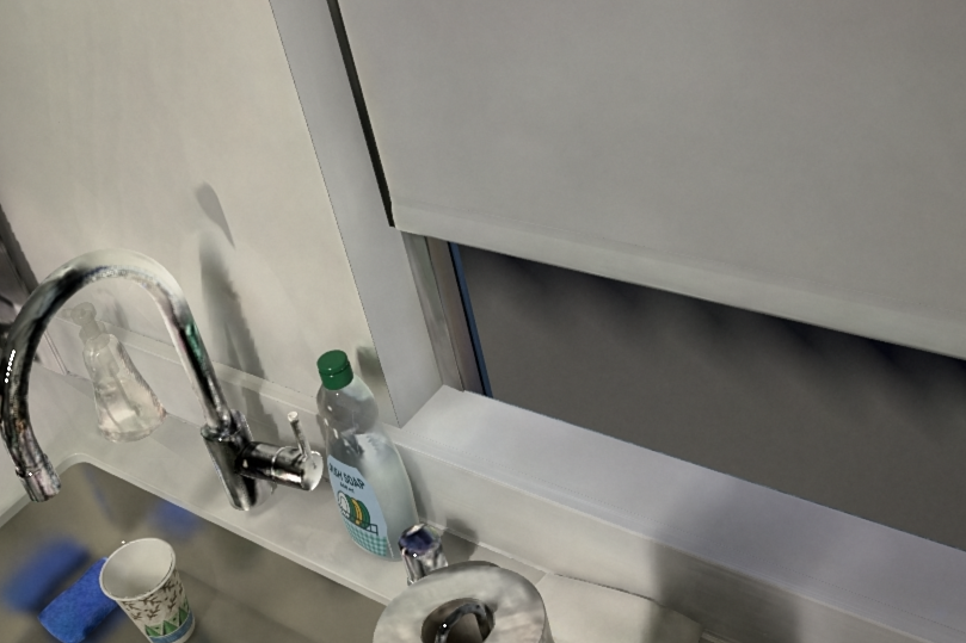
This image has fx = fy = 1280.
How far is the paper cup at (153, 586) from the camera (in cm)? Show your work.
Real span ~ 12.9 cm
Edges: (118, 548), (193, 629)
Span in pixels = sqrt((193 - 118)**2 + (629 - 548)**2) = 110 px
Depth = focal length * real span / span in pixels = 1280 * 12.9 / 110 = 150.1 cm
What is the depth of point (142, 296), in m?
1.449
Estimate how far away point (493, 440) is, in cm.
120.8
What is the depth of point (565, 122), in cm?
95.0
